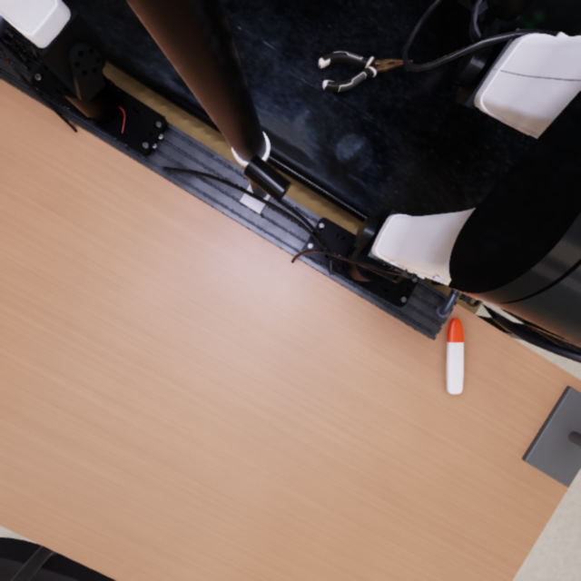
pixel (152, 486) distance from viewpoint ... 52.2 cm
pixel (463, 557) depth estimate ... 56.7 cm
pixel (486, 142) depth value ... 50.9 cm
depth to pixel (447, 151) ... 50.6 cm
